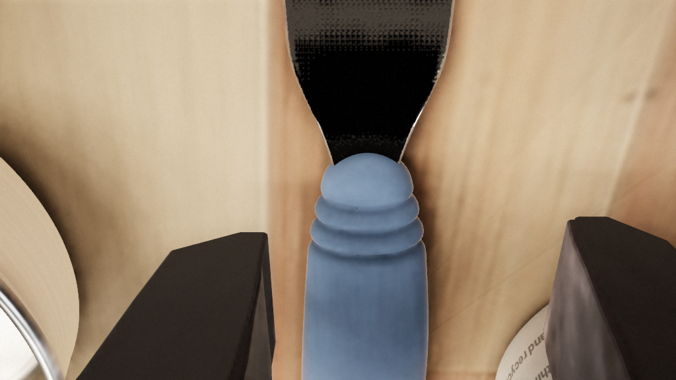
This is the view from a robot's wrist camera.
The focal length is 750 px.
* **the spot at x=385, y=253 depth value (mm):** 118
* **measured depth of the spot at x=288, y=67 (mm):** 115
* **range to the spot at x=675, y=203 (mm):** 131
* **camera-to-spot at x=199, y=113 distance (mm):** 119
